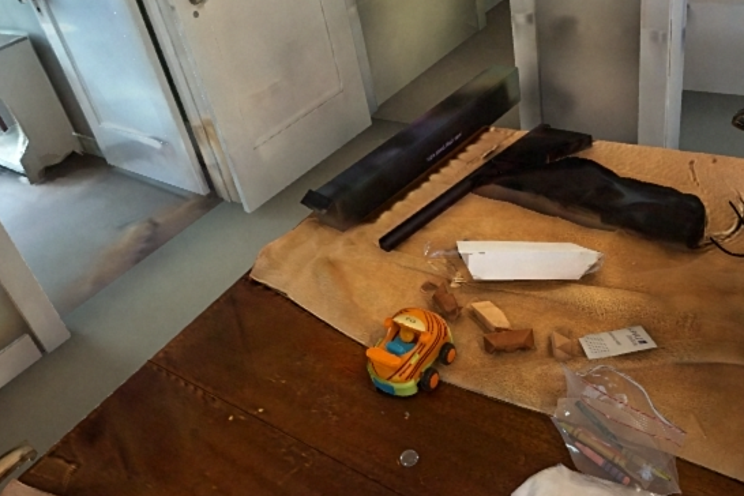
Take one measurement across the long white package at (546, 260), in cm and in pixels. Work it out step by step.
Physical size ≈ 19.3 cm
Edges: (464, 260), (603, 260)
Size in pixels = 603 − 464 = 139 px
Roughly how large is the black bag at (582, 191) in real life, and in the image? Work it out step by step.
Physical size ≈ 30.6 cm
Edges: (509, 170), (704, 227)
Size in pixels = √((704 − 509)² + (227 − 170)²) = 203 px
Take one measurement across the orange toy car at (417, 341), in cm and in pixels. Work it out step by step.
Physical size ≈ 11.7 cm
Edges: (388, 392), (434, 313)
Size in pixels = √((434 − 388)² + (392 − 313)²) = 91 px
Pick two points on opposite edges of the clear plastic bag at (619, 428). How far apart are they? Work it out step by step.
Physical size ≈ 10.3 cm
Edges: (579, 469), (649, 400)
Size in pixels = √((649 − 579)² + (469 − 400)²) = 98 px
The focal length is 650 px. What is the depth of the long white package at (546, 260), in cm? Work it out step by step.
Distance = focal length × physical size ÷ size in pixels = 650 × 19.3 ÷ 139 = 90.3 cm
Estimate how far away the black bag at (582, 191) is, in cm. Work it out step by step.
Distance = focal length × physical size ÷ size in pixels = 650 × 30.6 ÷ 203 = 98.0 cm
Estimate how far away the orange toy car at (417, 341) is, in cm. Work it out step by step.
Distance = focal length × physical size ÷ size in pixels = 650 × 11.7 ÷ 91 = 83.6 cm
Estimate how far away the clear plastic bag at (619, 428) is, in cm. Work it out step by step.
Distance = focal length × physical size ÷ size in pixels = 650 × 10.3 ÷ 98 = 68.3 cm
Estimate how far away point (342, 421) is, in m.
0.813
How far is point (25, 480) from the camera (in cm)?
83.7
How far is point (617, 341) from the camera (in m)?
0.801
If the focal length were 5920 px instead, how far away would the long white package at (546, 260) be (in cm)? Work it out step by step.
Distance = focal length × physical size ÷ size in pixels = 5920 × 19.3 ÷ 139 = 822.0 cm
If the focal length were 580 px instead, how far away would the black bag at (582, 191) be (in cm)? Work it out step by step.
Distance = focal length × physical size ÷ size in pixels = 580 × 30.6 ÷ 203 = 87.4 cm
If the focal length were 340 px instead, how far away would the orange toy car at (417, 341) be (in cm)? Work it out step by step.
Distance = focal length × physical size ÷ size in pixels = 340 × 11.7 ÷ 91 = 43.7 cm
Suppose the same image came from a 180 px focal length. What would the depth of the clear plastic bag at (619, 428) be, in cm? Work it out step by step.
Distance = focal length × physical size ÷ size in pixels = 180 × 10.3 ÷ 98 = 18.9 cm
